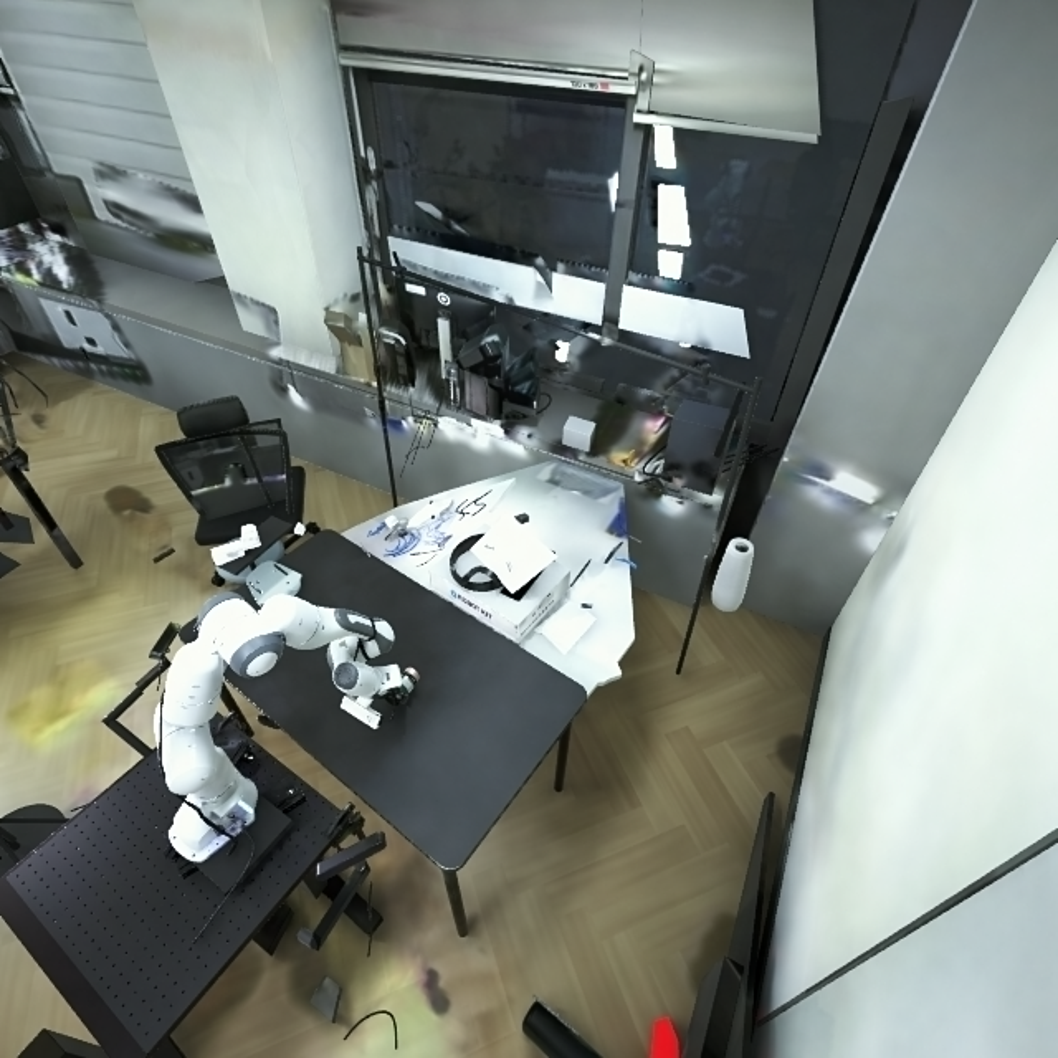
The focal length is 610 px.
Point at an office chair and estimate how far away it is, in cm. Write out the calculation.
Position in the image: (228, 498)
Edge pixels: (187, 499), (288, 453)
Size in the image = sqrt((288 - 187)**2 + (499 - 453)**2) = 111 px
True size ~ 52.0 cm
Depth = focal length * true size / size in the image = 610 * 52.0 / 111 = 285.8 cm
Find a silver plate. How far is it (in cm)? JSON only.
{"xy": [266, 581], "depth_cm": 230.2}
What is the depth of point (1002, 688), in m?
1.141
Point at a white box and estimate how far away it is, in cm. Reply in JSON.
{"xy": [511, 624], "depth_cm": 211.4}
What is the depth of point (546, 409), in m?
3.173
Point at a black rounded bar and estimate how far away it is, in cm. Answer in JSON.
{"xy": [538, 1020], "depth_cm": 189.2}
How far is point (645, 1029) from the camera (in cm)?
195.7
